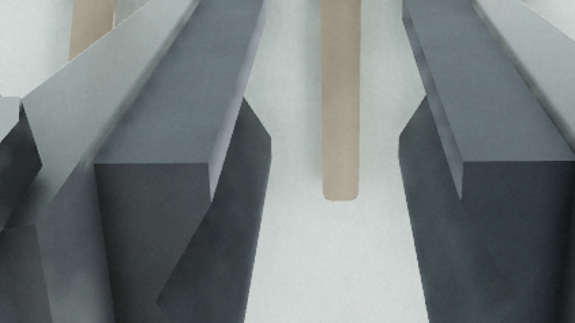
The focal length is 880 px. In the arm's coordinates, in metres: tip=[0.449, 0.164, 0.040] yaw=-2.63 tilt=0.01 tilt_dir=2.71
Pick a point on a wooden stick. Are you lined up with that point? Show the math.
Wooden stick: at (333, 33)
Where the gripper would land: (334, 61)
Gap right in the picture ≈ 0.000 m
Gap up in the picture ≈ 0.004 m
Picture right, in the arm's axes = (cos(yaw), sin(yaw)) = (cos(-2.63), sin(-2.63)) = (-0.872, -0.490)
Picture up, in the arm's axes = (-sin(yaw), cos(yaw)) = (0.490, -0.872)
Move = gap right * picture right + gap up * picture up = 0.000 * (-0.872, -0.490) + 0.004 * (0.490, -0.872) = (0.002, -0.003) m
New position = tip + move = (0.449, 0.164) + (0.002, -0.003) = (0.451, 0.161) m
Distance to move = sqrt(0.002^2 + (-0.003)^2) = 0.004 m
Lined up (within 0.02 m)? 0.004 < 0.02, so yes
